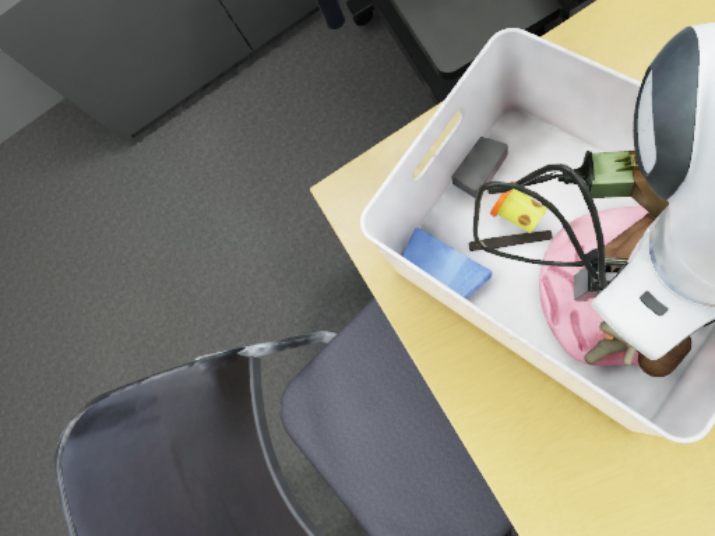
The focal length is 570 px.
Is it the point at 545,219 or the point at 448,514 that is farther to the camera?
the point at 448,514

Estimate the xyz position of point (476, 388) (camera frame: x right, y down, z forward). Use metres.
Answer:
(0.145, 0.147, 0.687)

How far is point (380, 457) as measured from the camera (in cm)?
93.6

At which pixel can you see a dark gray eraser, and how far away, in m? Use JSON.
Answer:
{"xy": [481, 170], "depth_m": 0.726}

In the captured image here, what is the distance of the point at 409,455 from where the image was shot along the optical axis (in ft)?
3.037

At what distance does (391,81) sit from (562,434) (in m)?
1.593

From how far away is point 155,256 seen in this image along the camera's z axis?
80.46 inches

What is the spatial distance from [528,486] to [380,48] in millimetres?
1747

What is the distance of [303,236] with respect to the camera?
1.920m

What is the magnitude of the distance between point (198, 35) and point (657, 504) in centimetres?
188.4

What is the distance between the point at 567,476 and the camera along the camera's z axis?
63.9cm

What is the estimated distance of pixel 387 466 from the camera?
930 millimetres

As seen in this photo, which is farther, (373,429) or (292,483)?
(292,483)

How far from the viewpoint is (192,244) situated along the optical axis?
201.9 centimetres

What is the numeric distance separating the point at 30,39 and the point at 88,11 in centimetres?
18.5

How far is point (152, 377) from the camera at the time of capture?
28.02 inches

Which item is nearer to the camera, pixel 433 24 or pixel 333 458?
pixel 433 24

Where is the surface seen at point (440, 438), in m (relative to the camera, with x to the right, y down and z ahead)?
(0.135, 0.279, 0.921)
